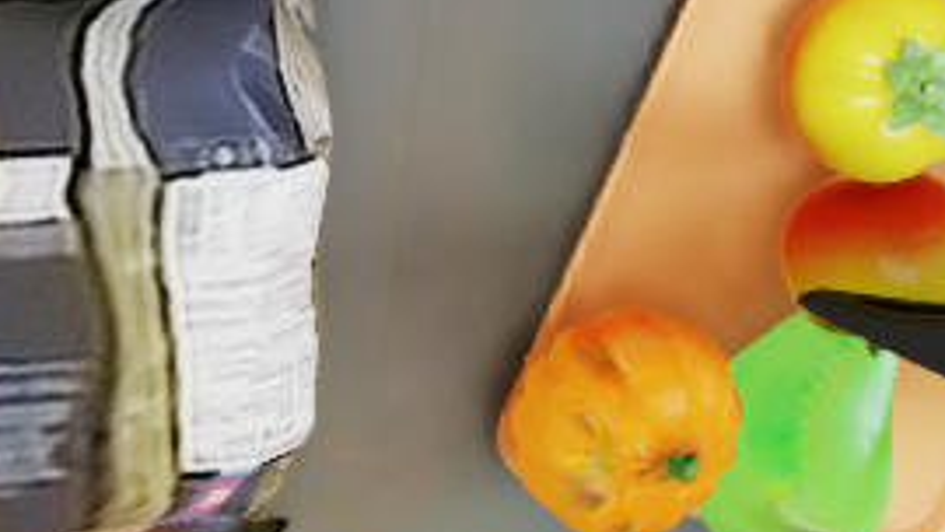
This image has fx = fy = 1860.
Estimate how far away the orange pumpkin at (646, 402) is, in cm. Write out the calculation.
Physical span ~ 8.3 cm
Endpoints: (551, 510), (706, 336)
Span in the image = sqrt((706 - 551)**2 + (510 - 336)**2) = 233 px
Distance from the camera = focal length * physical span / span in the image = 1860 * 8.3 / 233 = 66.3 cm
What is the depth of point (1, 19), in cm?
53.8
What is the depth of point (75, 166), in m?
0.547
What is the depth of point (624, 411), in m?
0.635
